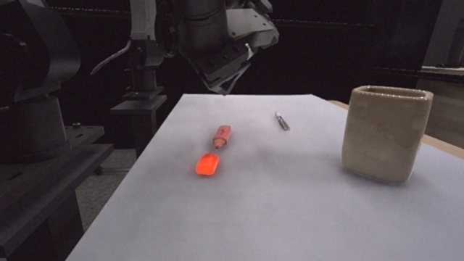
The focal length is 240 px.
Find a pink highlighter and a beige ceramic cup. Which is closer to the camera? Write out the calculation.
Pink highlighter: pixel (221, 134), depth: about 42.0 cm
Beige ceramic cup: pixel (391, 125), depth: about 27.3 cm
Depths: 27.3 < 42.0
Closer to the camera: beige ceramic cup
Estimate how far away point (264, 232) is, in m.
0.21
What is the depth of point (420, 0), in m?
1.33
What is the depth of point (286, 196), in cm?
26.7
